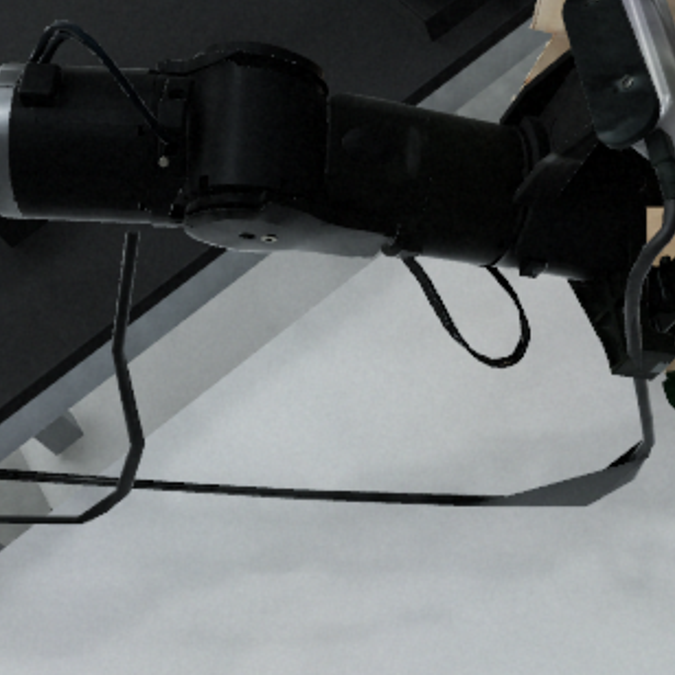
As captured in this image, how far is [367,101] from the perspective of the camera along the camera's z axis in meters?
0.465

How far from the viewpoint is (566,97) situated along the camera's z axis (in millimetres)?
465

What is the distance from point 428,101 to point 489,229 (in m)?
0.345

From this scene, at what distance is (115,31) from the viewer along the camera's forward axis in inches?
35.62

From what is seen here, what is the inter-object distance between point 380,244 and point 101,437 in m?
1.040

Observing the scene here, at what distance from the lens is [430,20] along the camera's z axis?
773 mm

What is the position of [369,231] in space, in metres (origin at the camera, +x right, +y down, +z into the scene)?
(0.012, -0.039, 0.457)

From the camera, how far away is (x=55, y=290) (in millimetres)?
793

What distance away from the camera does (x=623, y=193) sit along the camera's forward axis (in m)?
0.478

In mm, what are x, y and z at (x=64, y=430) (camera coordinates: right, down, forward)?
(-308, 104, 1447)

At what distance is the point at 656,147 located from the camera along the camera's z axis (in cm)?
41.9

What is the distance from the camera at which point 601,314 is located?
49.2 cm

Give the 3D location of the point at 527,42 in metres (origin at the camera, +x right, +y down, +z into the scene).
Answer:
(0.125, -0.194, 0.812)

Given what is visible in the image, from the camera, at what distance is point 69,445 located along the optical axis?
1467 millimetres

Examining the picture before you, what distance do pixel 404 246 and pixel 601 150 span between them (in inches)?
3.43
